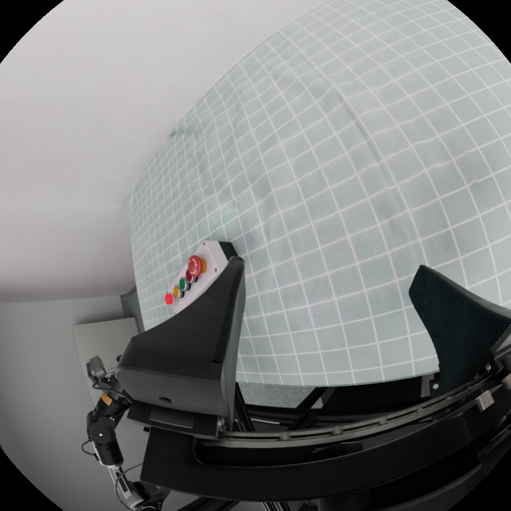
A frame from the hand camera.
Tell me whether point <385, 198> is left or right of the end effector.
Right.
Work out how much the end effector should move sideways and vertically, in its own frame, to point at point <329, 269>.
56 mm to the right; 101 mm down.
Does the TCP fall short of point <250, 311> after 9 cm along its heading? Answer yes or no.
Yes.
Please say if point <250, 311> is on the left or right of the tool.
Left.
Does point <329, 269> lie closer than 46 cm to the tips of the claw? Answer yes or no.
Yes.
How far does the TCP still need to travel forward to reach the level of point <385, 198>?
About 157 mm.
